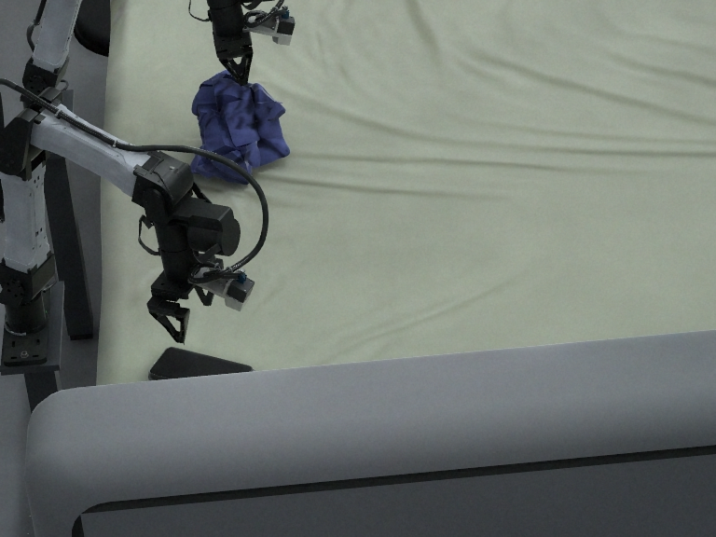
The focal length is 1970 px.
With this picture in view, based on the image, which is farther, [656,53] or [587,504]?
[656,53]

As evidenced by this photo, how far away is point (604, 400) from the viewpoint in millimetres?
2271

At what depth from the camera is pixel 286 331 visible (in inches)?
126.77

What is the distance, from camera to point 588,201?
3471mm

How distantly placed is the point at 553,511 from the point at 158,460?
467 mm

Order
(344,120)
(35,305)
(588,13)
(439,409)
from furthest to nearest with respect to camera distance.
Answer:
(588,13)
(344,120)
(35,305)
(439,409)

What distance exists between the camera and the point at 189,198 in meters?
2.939

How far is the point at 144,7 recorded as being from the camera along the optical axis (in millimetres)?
4107

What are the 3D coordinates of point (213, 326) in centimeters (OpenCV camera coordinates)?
(-23.8, 9.6, 323.8)

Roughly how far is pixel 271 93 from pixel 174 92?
0.626ft

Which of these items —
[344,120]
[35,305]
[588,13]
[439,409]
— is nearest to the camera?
[439,409]

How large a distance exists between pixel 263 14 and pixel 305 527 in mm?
1425

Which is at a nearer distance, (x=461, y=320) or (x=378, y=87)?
(x=461, y=320)

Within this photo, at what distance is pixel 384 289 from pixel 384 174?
13.22 inches

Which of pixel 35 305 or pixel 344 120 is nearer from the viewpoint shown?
pixel 35 305

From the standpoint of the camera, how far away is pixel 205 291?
3.317 metres

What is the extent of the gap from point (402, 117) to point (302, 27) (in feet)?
1.328

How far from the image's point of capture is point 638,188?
3.496 metres

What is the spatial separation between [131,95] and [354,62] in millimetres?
442

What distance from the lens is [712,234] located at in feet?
11.097

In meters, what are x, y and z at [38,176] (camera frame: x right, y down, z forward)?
(-0.491, -0.141, 3.030)

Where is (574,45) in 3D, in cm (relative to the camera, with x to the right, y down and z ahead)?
(42.9, -44.2, 390.5)

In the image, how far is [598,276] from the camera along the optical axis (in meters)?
3.303
